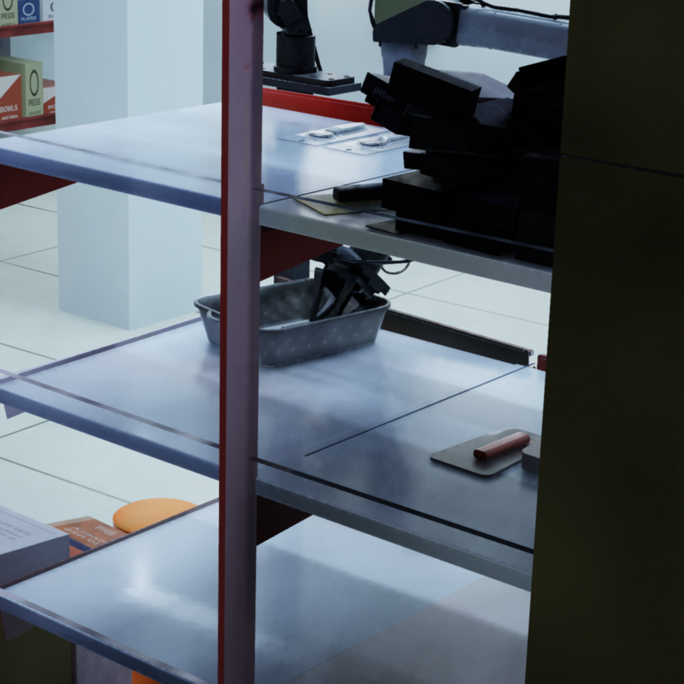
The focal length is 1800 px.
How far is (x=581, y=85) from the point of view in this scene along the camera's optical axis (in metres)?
1.01

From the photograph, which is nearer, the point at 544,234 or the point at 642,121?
the point at 642,121

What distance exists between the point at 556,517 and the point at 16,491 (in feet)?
10.09

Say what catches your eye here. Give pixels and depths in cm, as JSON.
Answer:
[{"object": "black box", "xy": [551, 69], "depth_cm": 188.1}, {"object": "white handled packaged bottle opener", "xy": [363, 146], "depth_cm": 241.2}]

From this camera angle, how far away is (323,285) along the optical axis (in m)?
2.69

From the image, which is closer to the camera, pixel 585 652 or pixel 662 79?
pixel 662 79

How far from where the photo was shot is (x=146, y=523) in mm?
2909

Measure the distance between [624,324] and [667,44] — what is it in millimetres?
161

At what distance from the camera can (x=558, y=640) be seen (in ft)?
3.62

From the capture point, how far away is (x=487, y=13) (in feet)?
8.32

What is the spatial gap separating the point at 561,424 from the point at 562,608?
0.387ft

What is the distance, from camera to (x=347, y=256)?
2672 mm

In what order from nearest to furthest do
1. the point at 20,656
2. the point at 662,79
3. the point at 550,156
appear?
the point at 662,79
the point at 550,156
the point at 20,656

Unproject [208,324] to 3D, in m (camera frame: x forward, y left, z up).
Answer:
(2.653, 0.197, 0.026)

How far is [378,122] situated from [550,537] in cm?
98.5

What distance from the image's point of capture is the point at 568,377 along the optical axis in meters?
1.06

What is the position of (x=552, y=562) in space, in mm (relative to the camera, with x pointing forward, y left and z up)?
(1095, -128, -134)

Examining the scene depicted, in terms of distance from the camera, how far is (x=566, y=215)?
1.03m
